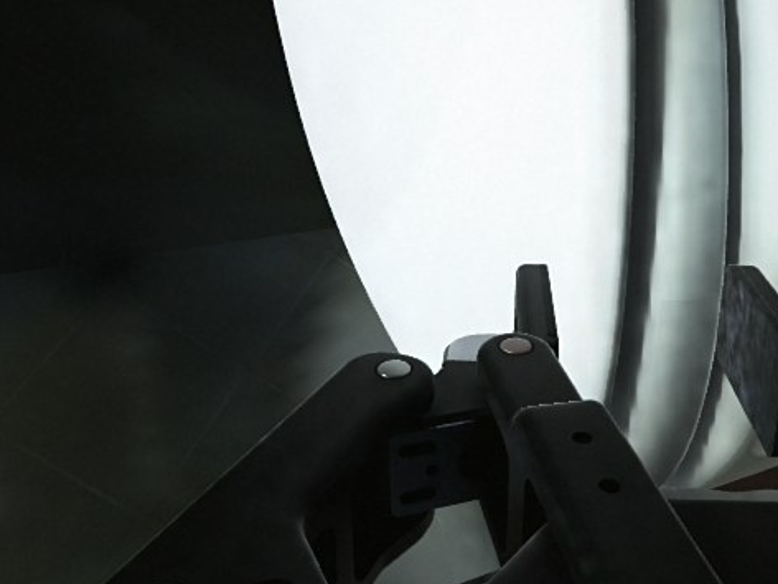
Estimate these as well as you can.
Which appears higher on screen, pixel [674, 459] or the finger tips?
the finger tips
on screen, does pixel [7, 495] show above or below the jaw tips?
below
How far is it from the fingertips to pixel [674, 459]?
approx. 3.3 inches
